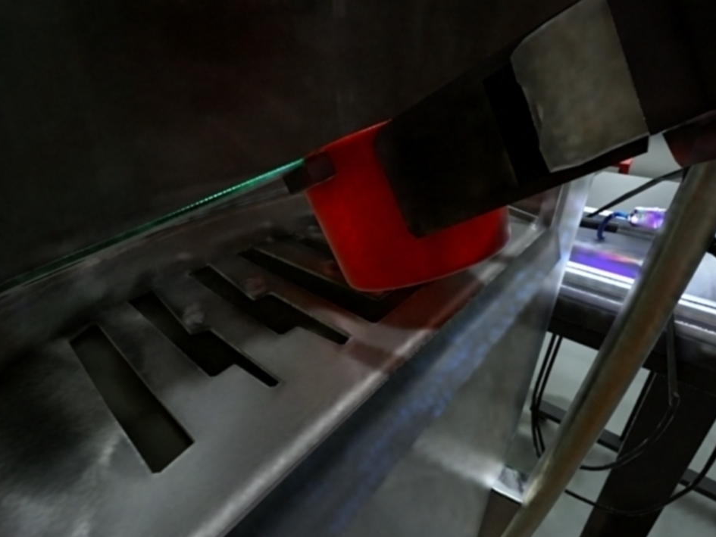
How far away from the viewer does the spot at <79, 491> sit, in centimeters? Use a full sentence.
Looking through the camera, the spot at <79, 491> is about 6.5 centimetres away.
How far are the spot at <151, 318> and the red measuring cup at <352, 179> from each other, in centimeters? Reply in plain English.
Straight-line distance, the spot at <151, 318> to the red measuring cup at <352, 179>: 7.4 centimetres.
Could you work out the distance between the spot at <386, 74> and the spot at <532, 26>, in centimeters? Use a full sentence.
The distance from the spot at <386, 74> to the spot at <532, 26> is 5.9 centimetres.
What's the as-the-crow-flies distance from the spot at <441, 385> to the spot at <439, 416>, in centimeters? Use a full sentence.
From the spot at <441, 385> to the spot at <439, 416> it is 3.6 centimetres.
In this picture, how far from the camera is the red measuring cup at <352, 179>, in centimeters? Use a full sentence.
The red measuring cup at <352, 179> is at a depth of 10.0 centimetres.
How much farther from the camera is the spot at <532, 26> than the spot at <439, 416>, in centimeters? Use a full sentence.
The depth offset of the spot at <532, 26> relative to the spot at <439, 416> is 3.7 centimetres.
Depth-wise, which is further back, the spot at <151, 318> or the spot at <386, 74>? Use a full sentence.
For the spot at <151, 318> versus the spot at <386, 74>, the deeper object is the spot at <386, 74>.
